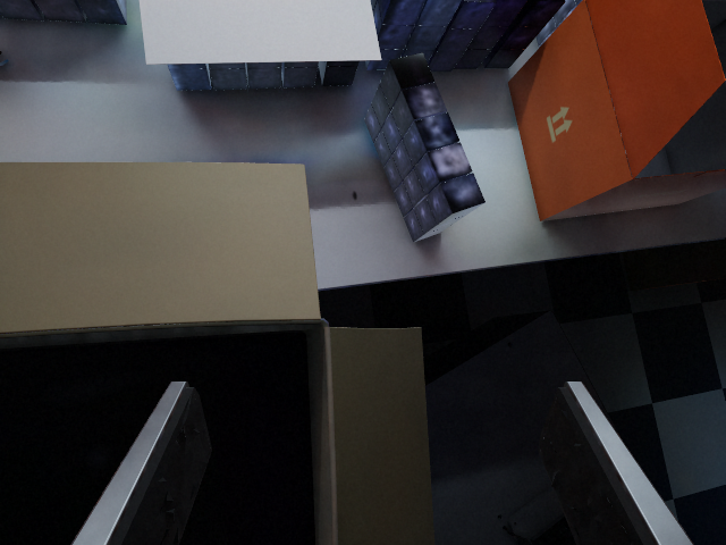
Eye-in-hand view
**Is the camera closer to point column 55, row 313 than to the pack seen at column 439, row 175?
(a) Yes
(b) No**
(a)

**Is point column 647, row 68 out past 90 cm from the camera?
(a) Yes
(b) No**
(b)

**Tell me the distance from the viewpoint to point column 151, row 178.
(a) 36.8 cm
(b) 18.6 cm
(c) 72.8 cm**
(a)

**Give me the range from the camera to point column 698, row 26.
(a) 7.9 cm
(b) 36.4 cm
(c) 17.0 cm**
(b)

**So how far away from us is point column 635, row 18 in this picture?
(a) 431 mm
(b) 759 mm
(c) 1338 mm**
(a)

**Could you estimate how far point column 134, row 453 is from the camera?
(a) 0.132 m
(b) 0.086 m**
(b)

